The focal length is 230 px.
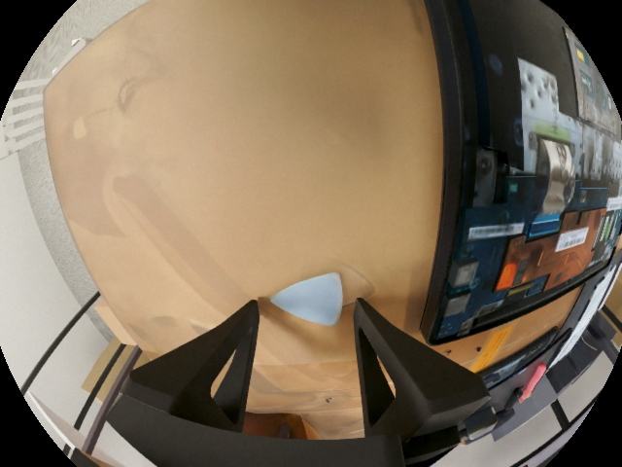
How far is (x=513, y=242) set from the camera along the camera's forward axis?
0.262 ft

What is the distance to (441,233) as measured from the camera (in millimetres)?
88

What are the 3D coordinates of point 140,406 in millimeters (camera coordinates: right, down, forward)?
(-40, 41, 32)

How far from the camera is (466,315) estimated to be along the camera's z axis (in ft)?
0.34

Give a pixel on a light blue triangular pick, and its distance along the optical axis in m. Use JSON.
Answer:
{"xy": [309, 298], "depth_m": 0.110}

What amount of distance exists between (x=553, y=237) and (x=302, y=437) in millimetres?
257

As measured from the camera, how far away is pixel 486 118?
0.06 metres

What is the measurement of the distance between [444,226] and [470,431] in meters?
0.36

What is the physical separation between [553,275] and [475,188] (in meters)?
0.11

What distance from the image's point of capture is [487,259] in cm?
8.6

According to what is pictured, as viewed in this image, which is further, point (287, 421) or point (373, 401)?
point (287, 421)

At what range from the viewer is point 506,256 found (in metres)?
0.08

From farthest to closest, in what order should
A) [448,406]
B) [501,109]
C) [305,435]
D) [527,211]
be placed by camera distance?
[305,435] → [527,211] → [501,109] → [448,406]

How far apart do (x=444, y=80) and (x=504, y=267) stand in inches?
3.63

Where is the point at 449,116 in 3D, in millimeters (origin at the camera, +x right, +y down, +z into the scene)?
(51, -43, 66)

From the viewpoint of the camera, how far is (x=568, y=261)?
86 millimetres

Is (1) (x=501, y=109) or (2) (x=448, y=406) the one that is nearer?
(2) (x=448, y=406)

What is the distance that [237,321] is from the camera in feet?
0.27
